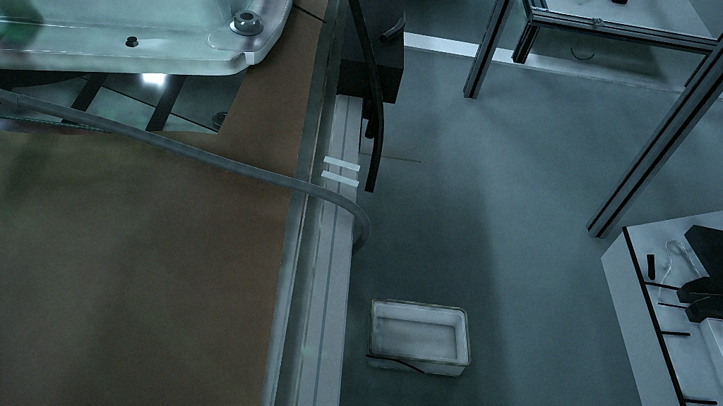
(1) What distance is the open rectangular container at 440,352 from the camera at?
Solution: approx. 3 ft
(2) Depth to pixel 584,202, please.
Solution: approx. 5 ft
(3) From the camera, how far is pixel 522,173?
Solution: approx. 5 ft
